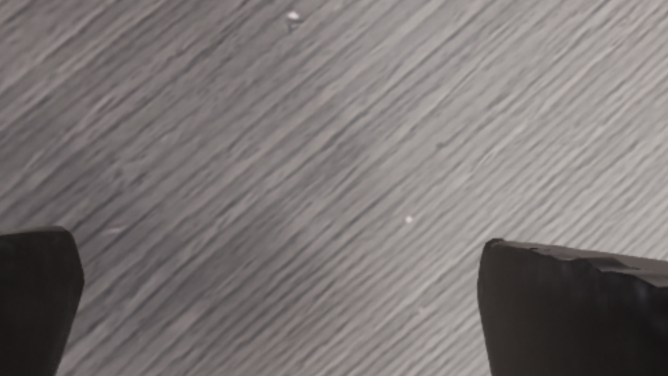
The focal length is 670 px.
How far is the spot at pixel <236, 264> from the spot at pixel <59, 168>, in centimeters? It's about 4.4 cm.
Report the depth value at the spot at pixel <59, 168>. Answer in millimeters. Its depth is about 146 mm.
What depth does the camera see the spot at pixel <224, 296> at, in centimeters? About 15.0 cm.
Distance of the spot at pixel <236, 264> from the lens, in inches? About 5.9 in.
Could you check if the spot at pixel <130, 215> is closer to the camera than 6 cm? No.
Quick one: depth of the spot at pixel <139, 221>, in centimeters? About 14.8 cm from the camera.
